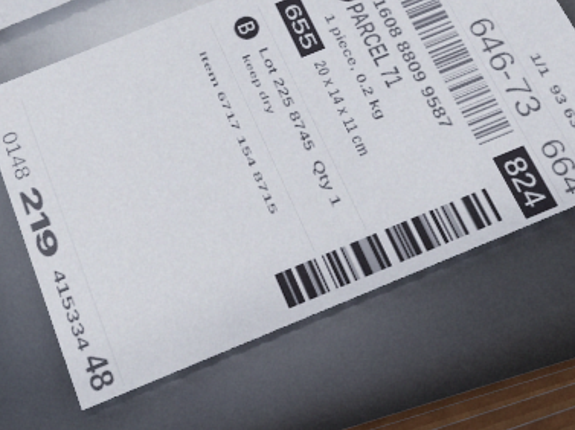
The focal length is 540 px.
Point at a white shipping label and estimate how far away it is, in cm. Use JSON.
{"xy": [409, 58], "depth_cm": 12.3}
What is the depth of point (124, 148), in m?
0.123
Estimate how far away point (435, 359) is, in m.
0.113
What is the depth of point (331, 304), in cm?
11.3
